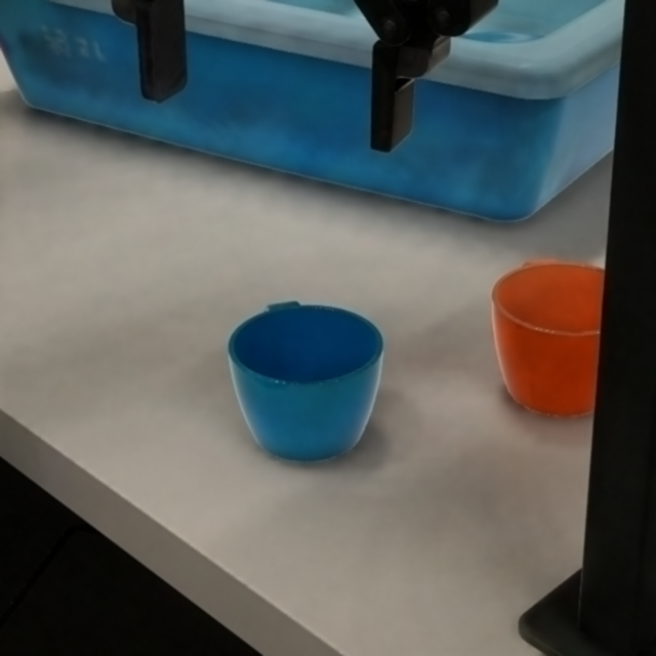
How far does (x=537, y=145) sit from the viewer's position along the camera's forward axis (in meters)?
0.662

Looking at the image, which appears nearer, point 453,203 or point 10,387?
point 10,387

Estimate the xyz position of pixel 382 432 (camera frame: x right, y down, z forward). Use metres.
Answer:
(0.021, 0.041, 0.543)

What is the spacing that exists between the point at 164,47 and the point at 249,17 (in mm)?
206

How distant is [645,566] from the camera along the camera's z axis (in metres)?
0.412

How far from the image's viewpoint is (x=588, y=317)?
1.882 ft

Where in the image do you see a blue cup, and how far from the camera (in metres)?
[286, 392], 0.500 metres

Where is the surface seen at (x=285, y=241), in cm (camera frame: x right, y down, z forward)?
(-2.1, -4.3, 68.7)

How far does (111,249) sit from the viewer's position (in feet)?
2.237

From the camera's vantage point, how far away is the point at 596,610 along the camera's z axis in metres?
0.430

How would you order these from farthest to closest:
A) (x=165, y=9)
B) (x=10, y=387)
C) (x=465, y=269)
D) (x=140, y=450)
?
1. (x=465, y=269)
2. (x=10, y=387)
3. (x=140, y=450)
4. (x=165, y=9)

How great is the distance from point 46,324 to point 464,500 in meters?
0.220

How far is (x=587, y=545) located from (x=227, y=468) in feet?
0.510

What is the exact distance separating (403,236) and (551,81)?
11.4cm

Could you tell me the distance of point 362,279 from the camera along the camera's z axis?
25.65 inches

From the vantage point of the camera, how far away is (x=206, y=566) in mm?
482

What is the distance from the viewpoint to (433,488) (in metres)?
0.511

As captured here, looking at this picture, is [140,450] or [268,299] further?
[268,299]
